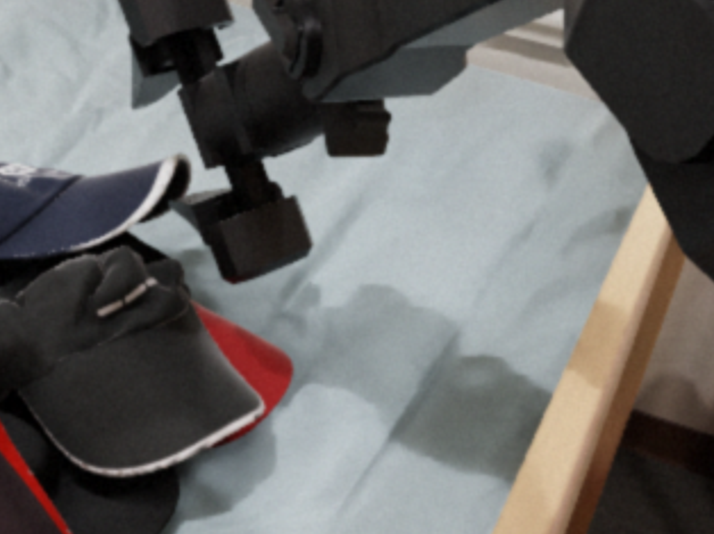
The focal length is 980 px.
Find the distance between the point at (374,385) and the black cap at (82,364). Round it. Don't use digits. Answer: twenty centimetres
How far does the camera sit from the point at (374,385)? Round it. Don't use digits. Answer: sixty-five centimetres
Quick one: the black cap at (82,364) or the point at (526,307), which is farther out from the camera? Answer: the point at (526,307)
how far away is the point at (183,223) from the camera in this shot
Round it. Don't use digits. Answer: seventy-eight centimetres
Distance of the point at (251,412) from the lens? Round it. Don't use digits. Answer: fifty-four centimetres
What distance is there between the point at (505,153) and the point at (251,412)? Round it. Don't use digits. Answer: forty-nine centimetres
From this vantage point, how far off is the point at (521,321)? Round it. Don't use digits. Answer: seventy-one centimetres
